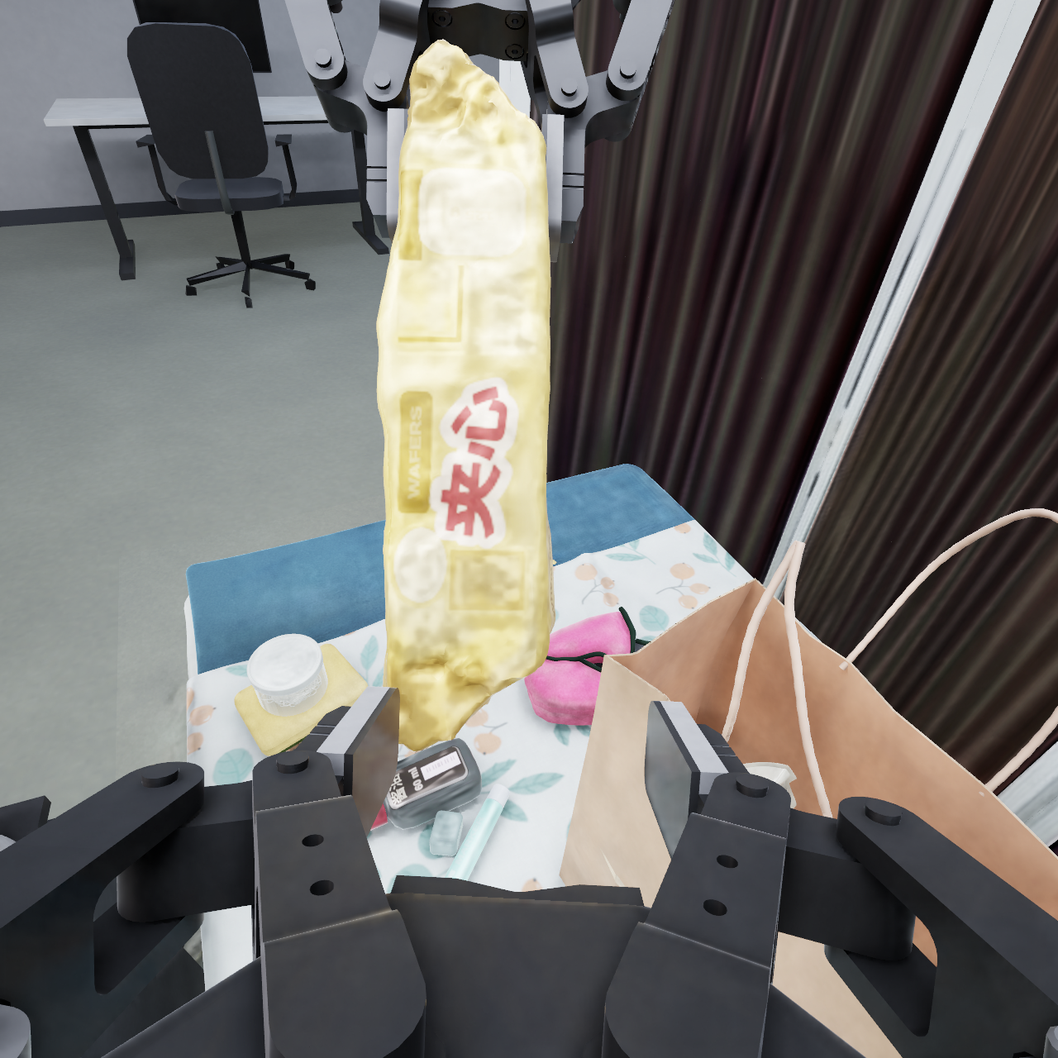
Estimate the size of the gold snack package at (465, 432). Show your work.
Actual size ≈ 19.1 cm
Endpoints: (459, 47), (470, 718)
Size in pixels = √((470 - 459)² + (718 - 47)²) = 671 px
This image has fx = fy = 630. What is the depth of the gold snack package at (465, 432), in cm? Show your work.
Distance from the camera = focal length · actual size / size in pixels = 630 · 19.1 / 671 = 17.9 cm
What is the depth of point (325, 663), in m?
0.585
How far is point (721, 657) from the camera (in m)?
0.401
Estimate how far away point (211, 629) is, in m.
0.646
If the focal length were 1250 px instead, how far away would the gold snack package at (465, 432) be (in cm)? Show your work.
Distance from the camera = focal length · actual size / size in pixels = 1250 · 19.1 / 671 = 35.6 cm
